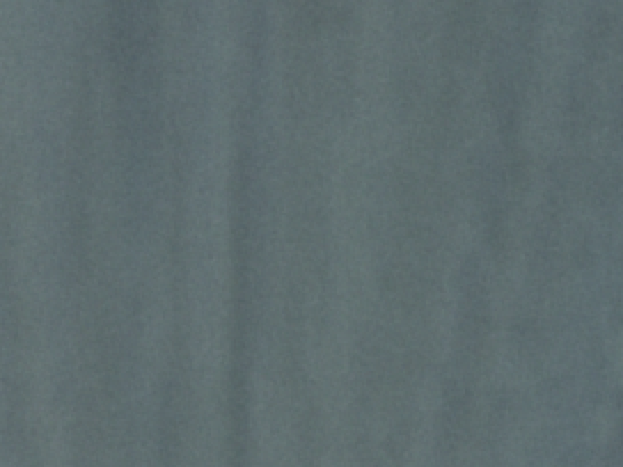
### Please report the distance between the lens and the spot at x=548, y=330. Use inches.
From where the picture was taken, the spot at x=548, y=330 is about 1.0 in away.

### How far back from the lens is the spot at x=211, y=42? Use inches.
The spot at x=211, y=42 has a depth from the camera of 0.8 in.

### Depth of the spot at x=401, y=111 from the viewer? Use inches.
The estimated depth of the spot at x=401, y=111 from the camera is 0.8 in.

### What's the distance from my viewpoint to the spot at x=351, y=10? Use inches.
Measured from the camera, the spot at x=351, y=10 is 0.8 in away.

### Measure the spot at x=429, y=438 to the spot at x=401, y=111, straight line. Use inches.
The spot at x=429, y=438 and the spot at x=401, y=111 sit about 0.3 in from each other.

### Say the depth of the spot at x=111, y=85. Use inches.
The spot at x=111, y=85 sits 0.8 in from the camera.

